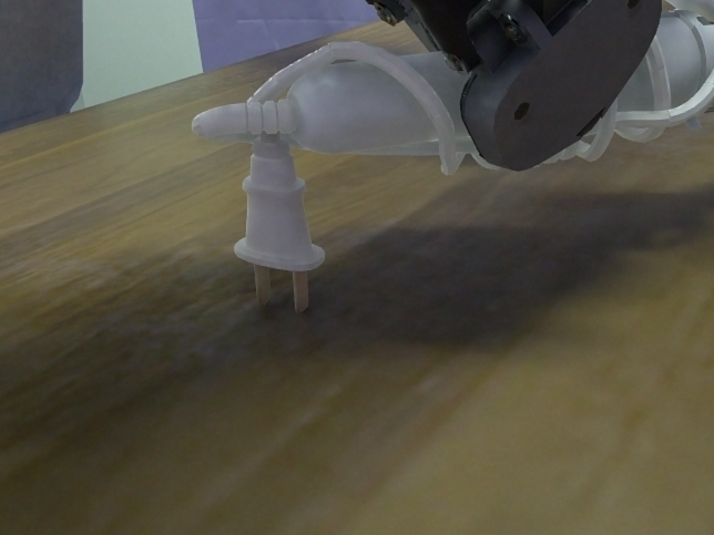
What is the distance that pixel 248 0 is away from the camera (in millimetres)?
1109

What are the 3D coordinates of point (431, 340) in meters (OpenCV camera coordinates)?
(0.020, 0.019, 0.234)

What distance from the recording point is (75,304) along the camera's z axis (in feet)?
0.91

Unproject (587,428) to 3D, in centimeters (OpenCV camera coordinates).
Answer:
(4.9, 3.4, 19.0)

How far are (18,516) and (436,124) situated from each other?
0.14 meters

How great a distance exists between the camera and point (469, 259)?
282 millimetres

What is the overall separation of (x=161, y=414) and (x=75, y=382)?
0.03 meters

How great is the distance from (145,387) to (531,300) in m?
0.11

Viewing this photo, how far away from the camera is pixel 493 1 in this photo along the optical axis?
0.22 metres

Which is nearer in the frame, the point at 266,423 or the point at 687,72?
the point at 266,423

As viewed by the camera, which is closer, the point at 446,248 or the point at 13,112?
the point at 446,248

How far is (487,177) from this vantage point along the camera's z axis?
360 millimetres

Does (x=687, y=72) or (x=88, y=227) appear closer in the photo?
(x=687, y=72)

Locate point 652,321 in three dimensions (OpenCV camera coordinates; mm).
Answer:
(76, 14, 233)

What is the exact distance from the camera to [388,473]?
0.18 metres

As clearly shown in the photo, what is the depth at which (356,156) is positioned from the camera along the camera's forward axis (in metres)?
0.41

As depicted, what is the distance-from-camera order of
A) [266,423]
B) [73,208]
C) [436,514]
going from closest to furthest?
1. [436,514]
2. [266,423]
3. [73,208]

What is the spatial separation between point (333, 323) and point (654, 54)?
11.7 centimetres

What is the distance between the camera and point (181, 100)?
1.897 feet

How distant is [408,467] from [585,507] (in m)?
0.04

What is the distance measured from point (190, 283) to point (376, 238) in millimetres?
66

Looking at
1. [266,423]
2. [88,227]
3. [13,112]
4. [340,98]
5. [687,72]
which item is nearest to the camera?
[266,423]

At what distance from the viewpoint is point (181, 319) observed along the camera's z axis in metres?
0.26
